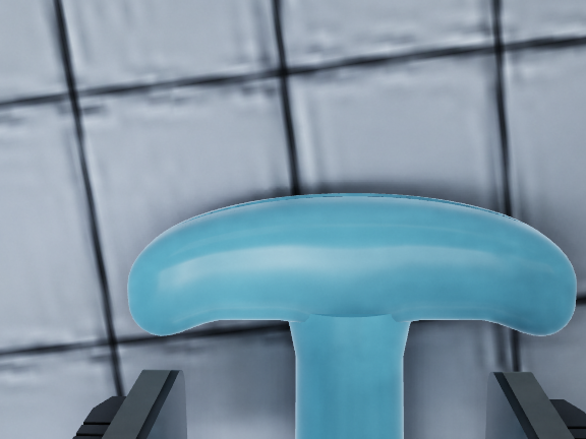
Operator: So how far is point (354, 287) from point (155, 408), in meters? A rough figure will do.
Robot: about 0.04 meters
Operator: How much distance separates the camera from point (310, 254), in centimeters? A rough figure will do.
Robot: about 14 centimeters
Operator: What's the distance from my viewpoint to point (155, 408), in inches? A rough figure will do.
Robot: about 5 inches
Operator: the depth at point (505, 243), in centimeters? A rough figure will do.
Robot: about 14 centimeters
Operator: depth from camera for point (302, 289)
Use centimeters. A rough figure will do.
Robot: about 14 centimeters
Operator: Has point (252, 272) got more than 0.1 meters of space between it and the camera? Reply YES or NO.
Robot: YES
